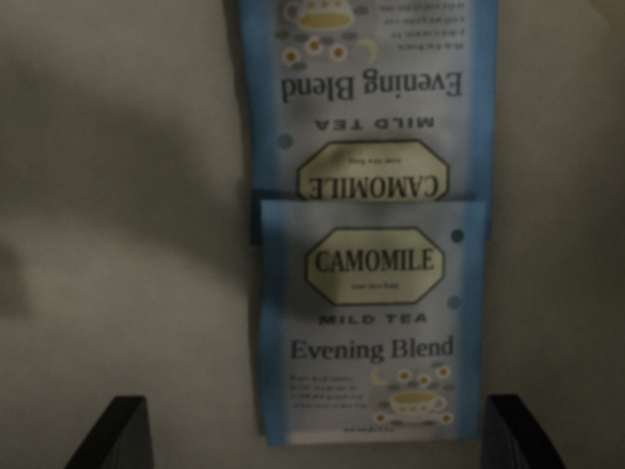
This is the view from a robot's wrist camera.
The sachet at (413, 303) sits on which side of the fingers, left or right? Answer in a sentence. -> The lateral correction needed for the sachet at (413, 303) is to the right.
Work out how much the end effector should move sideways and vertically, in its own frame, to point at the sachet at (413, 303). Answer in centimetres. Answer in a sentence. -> The sideways and vertical offset from the gripper's axis to the sachet at (413, 303) is 2.7 cm right and 1.8 cm up.
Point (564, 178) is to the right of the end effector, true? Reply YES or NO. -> YES
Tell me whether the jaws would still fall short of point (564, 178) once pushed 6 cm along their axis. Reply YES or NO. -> NO
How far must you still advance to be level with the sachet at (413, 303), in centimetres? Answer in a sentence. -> The remaining forward travel before the fingers are even with the sachet at (413, 303) is 2.7 cm.
